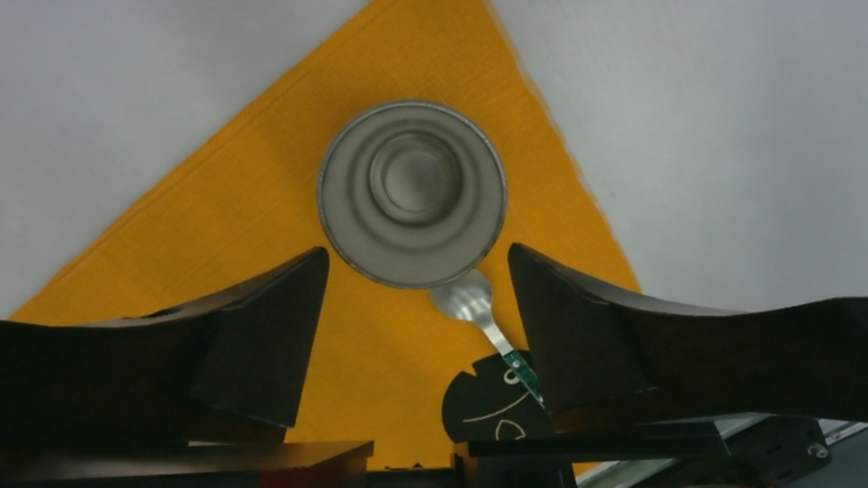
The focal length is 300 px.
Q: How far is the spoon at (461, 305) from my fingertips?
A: I'd put it at 10 cm.
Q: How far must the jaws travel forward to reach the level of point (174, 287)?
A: 2 cm.
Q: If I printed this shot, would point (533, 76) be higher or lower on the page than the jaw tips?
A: Point (533, 76) is higher in the shot.
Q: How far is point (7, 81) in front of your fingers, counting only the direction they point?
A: Looks like 10 cm.
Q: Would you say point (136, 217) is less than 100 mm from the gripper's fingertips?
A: Nope.
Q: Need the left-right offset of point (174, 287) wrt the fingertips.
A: 18 cm to the left, more or less.
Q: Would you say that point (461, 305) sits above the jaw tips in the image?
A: Nope.
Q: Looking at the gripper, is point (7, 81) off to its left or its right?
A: Left, I think.
